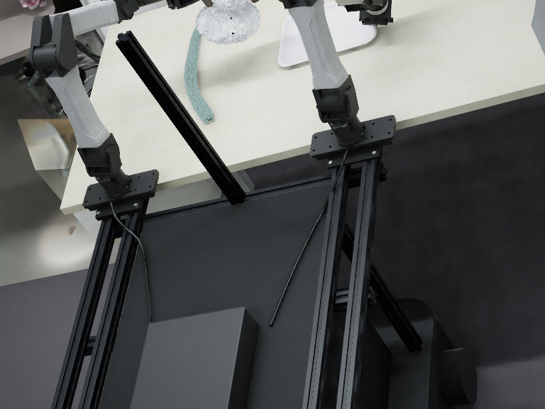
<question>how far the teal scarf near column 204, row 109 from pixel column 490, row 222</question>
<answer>That's roughly 91 cm.</answer>
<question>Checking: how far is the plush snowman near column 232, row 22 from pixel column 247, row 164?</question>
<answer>roughly 35 cm</answer>
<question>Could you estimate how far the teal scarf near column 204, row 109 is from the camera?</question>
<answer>The camera is 322 cm from the teal scarf near column 204, row 109.</answer>
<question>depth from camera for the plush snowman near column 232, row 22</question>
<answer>314 cm.</answer>
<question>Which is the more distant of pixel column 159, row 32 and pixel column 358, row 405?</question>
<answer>Pixel column 159, row 32 is the more distant one.</answer>
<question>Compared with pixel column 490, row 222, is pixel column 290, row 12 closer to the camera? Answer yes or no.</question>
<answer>yes</answer>
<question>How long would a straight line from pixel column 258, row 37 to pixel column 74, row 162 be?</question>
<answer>57 cm or so.</answer>
